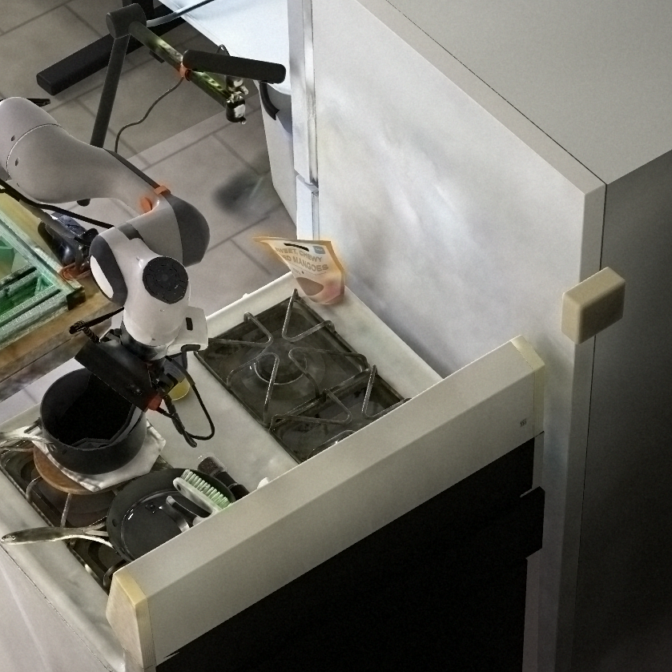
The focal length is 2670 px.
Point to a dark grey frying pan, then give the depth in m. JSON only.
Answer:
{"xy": [114, 509], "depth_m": 4.169}

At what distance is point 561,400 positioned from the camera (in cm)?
418.4

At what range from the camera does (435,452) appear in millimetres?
4061

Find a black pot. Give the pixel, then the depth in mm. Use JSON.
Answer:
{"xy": [71, 461], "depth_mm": 4213}

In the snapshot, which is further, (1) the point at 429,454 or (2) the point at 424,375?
(2) the point at 424,375

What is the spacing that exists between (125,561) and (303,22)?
3.012 ft

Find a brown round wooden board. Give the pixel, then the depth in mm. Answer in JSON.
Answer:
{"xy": [41, 462], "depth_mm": 4271}

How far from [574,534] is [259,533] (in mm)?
731

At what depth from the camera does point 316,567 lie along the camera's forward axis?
4041 millimetres

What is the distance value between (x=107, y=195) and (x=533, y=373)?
0.70 meters

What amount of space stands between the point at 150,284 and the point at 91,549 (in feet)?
1.91

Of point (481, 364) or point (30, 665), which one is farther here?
point (30, 665)

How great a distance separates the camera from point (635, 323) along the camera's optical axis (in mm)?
4135

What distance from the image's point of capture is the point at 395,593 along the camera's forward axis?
420.0 cm

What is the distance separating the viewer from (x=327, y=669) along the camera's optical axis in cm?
421.0

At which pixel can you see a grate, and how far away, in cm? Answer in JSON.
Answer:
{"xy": [216, 340], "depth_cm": 446.2}

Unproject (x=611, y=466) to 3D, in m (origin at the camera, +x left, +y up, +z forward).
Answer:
(-0.450, -0.213, 4.360)

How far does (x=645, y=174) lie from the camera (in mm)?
3899

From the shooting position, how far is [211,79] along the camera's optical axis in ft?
14.89

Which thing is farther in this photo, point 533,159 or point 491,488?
point 491,488

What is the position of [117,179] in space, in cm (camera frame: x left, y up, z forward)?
(32.9, 23.5, 402.7)
